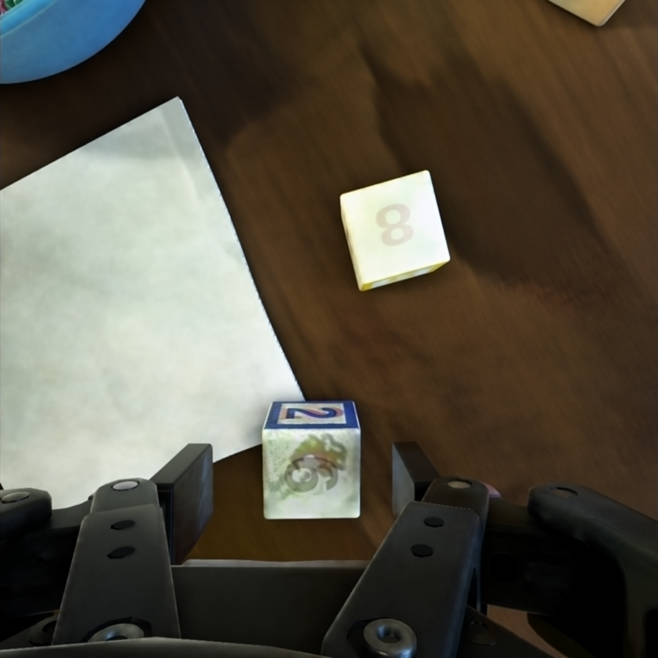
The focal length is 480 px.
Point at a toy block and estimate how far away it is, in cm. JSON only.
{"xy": [307, 452], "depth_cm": 14.9}
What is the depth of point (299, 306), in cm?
18.2
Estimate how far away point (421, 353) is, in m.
0.181
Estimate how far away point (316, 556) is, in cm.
18.4
